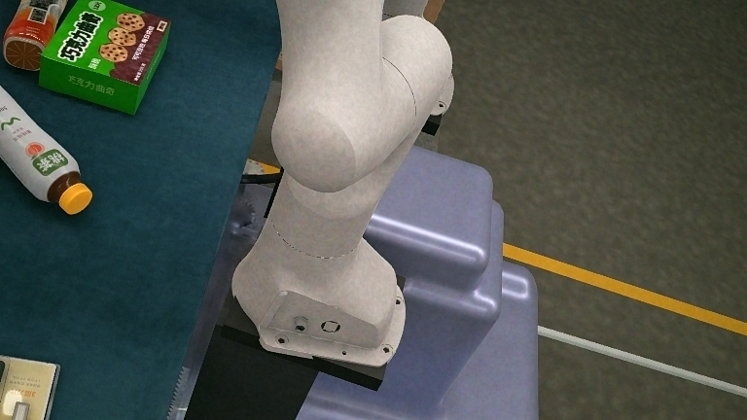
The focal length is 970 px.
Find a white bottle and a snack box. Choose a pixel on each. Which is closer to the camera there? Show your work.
White bottle: pixel (45, 183), depth ≈ 117.6 cm
Snack box: pixel (91, 65), depth ≈ 132.2 cm
Depths: 117.6 < 132.2
Closer: white bottle
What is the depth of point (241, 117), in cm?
142.9
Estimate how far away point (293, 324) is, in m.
1.156
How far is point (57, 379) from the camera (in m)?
1.063
